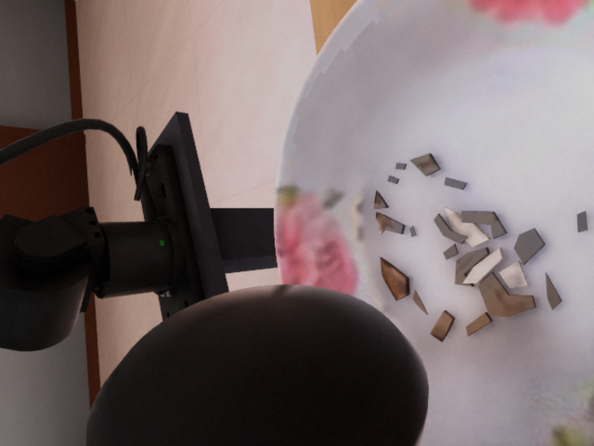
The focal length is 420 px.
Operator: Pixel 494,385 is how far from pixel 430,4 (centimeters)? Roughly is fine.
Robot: The direct distance between pixel 430,4 and pixel 494,385 works out to 15 cm.
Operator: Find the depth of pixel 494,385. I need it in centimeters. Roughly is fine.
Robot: Pixel 494,385 lies at roughly 16 cm from the camera.
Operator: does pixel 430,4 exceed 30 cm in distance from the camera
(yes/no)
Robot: No
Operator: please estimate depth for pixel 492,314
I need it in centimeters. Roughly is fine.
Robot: Pixel 492,314 is at a depth of 17 cm.
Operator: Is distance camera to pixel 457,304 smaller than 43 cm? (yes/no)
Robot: Yes
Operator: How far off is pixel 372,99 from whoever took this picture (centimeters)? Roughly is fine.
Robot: Seen from the camera, pixel 372,99 lies at a depth of 20 cm.
